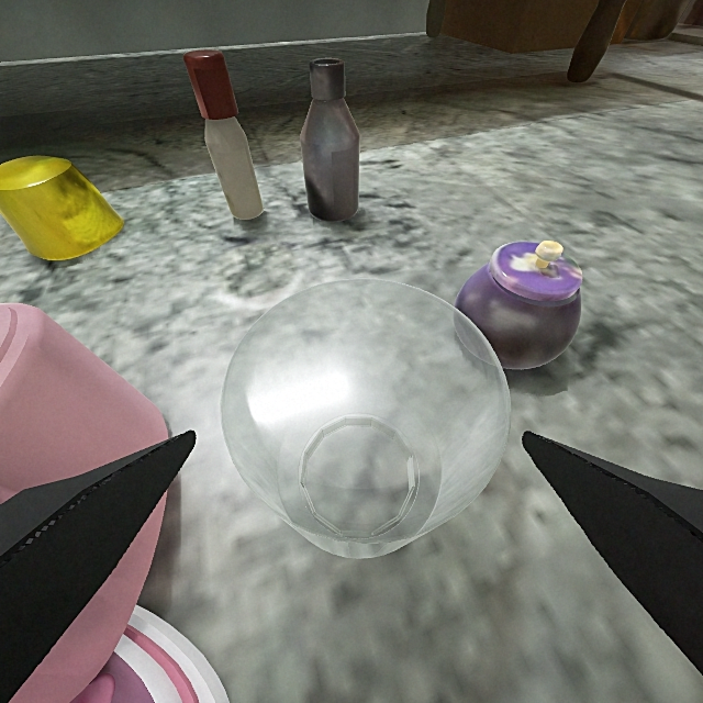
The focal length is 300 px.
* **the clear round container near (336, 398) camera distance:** 0.08 m
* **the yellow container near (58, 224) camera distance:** 0.32 m
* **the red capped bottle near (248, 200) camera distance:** 0.36 m
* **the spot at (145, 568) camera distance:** 0.14 m
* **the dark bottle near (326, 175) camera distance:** 0.33 m
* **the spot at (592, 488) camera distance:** 0.06 m
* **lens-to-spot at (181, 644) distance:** 0.14 m
